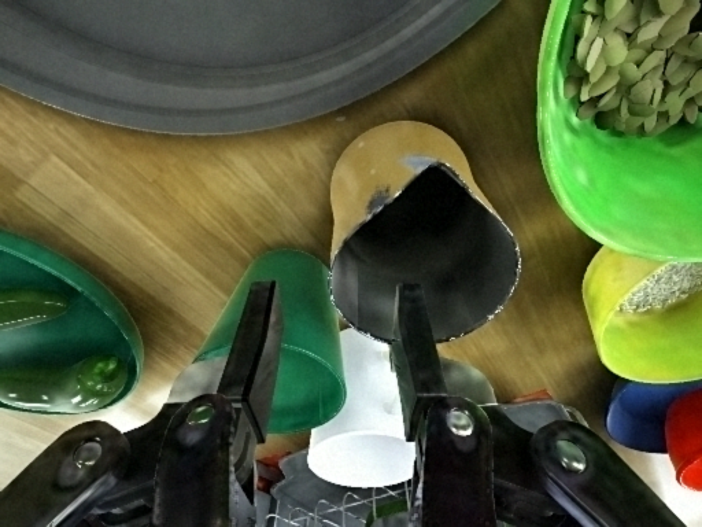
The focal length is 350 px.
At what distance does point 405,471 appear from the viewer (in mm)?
229

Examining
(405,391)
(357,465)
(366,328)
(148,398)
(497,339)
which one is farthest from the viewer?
(148,398)

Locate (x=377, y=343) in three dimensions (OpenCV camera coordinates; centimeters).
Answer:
(1.8, 5.5, 24.4)

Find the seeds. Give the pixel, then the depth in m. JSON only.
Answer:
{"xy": [664, 24], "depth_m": 0.133}

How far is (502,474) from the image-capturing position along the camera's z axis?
0.213 feet

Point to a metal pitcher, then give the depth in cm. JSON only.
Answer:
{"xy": [407, 220], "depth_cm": 20.5}

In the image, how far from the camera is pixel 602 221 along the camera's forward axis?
0.14 m

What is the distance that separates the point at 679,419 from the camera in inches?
11.64

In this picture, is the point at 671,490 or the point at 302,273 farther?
the point at 671,490

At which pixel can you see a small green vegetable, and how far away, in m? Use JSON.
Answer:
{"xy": [39, 309], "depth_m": 0.220}

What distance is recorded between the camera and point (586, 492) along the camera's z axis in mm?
58

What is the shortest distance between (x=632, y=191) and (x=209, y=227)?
21.6cm

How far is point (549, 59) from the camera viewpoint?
0.10m

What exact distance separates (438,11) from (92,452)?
17.4cm

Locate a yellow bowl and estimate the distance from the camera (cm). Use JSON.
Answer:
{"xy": [678, 325], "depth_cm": 23.9}

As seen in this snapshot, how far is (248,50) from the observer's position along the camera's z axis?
154 millimetres

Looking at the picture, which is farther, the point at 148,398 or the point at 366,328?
the point at 148,398

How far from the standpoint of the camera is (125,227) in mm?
210

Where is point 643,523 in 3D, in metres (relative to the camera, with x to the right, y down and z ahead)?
(0.045, 0.040, 0.054)

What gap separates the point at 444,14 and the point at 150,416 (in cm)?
38.8

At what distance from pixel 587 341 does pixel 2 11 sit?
1.258ft
